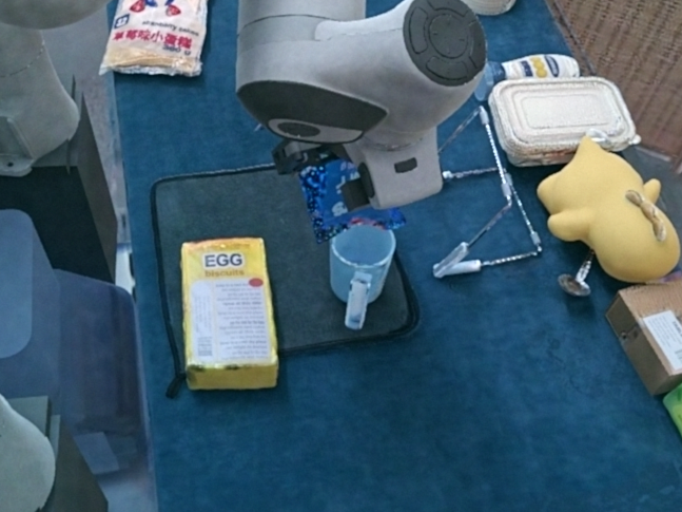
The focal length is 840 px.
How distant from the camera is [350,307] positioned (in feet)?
3.209

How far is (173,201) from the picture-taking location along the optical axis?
3.636 ft

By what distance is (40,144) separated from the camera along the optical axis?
1.105 m

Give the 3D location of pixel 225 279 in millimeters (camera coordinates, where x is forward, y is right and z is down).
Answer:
(982, -136, 27)

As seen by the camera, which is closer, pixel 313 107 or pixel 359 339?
pixel 313 107

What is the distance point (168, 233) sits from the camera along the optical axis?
1080 millimetres

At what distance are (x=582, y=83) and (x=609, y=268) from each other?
30.2 centimetres

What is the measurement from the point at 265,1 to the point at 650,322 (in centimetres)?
63.7

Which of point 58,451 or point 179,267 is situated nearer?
point 58,451

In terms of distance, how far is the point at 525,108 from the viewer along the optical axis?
3.806 ft

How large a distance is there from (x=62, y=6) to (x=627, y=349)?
0.814 metres

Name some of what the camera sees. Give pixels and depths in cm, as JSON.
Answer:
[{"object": "white food container", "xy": [597, 106], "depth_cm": 116.9}, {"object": "yellow plush toy", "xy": [628, 240], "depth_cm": 99.7}, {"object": "brown cardboard box", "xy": [660, 347], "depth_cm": 97.5}]

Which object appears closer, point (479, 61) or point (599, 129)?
point (479, 61)

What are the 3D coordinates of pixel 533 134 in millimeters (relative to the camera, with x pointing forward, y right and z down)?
(1131, 262, -165)

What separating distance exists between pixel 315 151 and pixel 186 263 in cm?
27.0

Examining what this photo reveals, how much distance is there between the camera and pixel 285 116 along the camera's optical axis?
0.598m

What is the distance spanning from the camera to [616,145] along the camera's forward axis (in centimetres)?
113.2

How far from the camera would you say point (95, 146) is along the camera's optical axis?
1.299m
